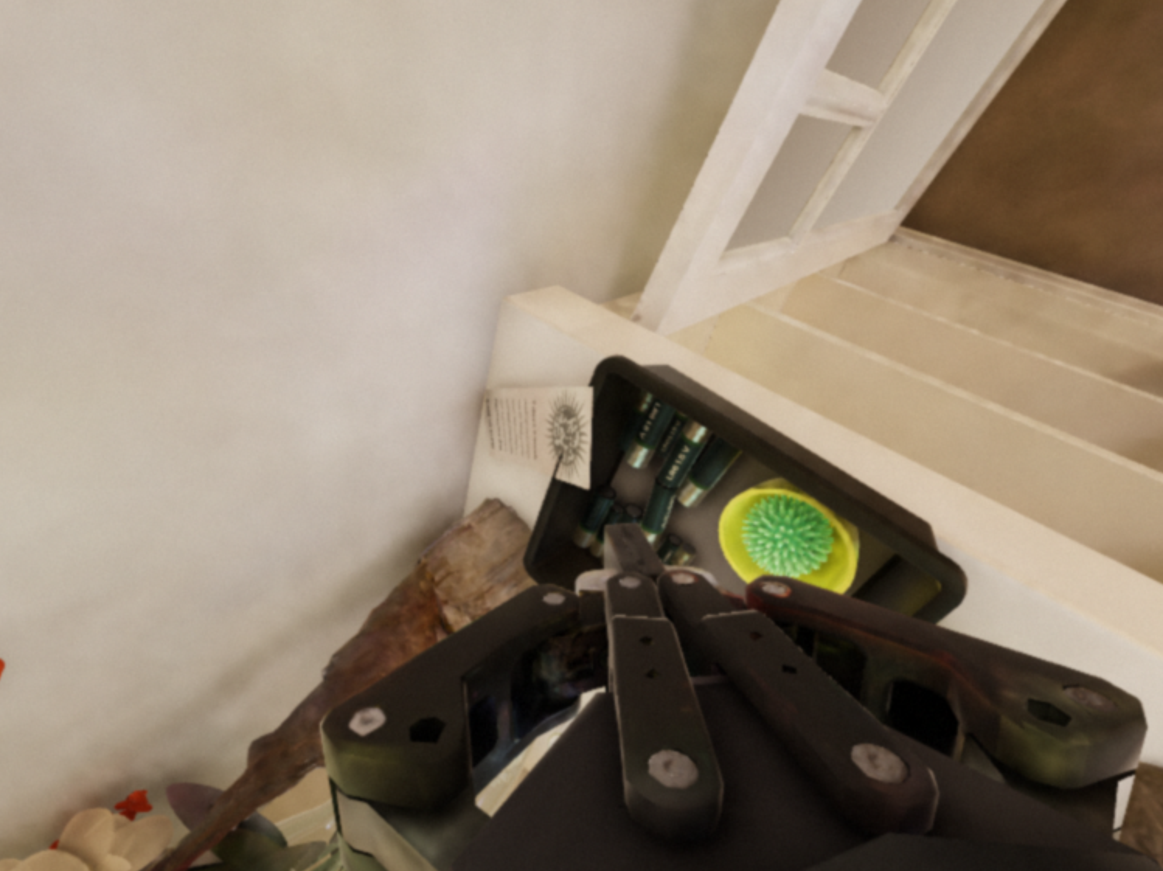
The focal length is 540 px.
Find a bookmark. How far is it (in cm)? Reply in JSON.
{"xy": [513, 435], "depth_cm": 36.6}
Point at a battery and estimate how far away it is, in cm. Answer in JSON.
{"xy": [701, 480], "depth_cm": 28.6}
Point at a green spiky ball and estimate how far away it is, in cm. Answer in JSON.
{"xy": [781, 536], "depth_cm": 24.3}
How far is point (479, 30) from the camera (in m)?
0.25
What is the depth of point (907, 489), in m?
0.26
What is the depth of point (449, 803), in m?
0.08
